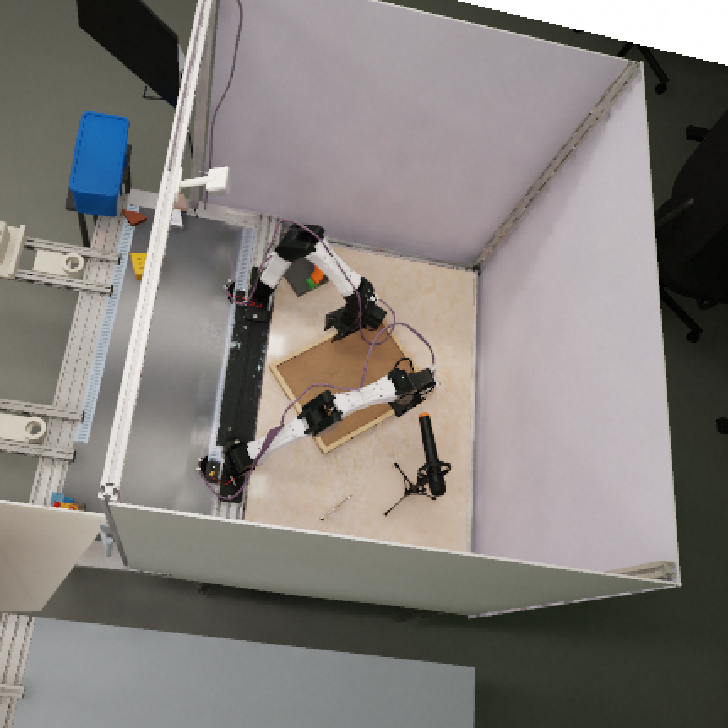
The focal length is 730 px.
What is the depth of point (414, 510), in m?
2.289
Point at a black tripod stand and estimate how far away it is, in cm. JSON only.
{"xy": [421, 475], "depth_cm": 207.1}
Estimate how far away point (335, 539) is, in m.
1.297
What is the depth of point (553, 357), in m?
2.006
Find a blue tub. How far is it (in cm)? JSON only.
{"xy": [93, 152], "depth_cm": 235.7}
